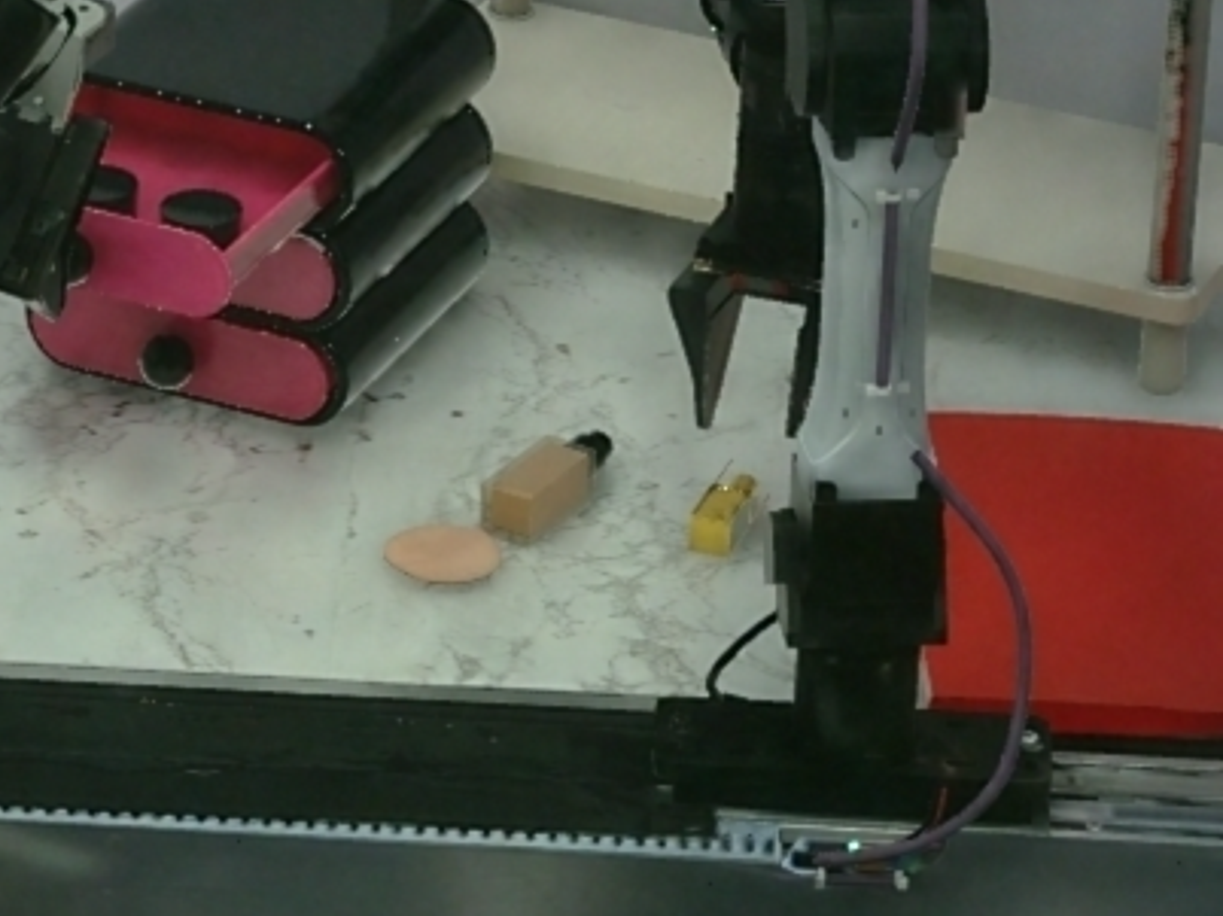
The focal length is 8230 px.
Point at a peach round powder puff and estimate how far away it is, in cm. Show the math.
Position in the image: (476, 558)
Opposite edges: (383, 553), (501, 553)
Apparent size = 501 - 383 = 118 px
Real size ≈ 6.3 cm
Depth = focal length × real size / apparent size = 8230 × 6.3 / 118 = 439.4 cm
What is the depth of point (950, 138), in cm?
402.4
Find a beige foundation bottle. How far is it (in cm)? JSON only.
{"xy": [509, 500], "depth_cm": 438.7}
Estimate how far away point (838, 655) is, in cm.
412.1
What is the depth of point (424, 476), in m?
4.468
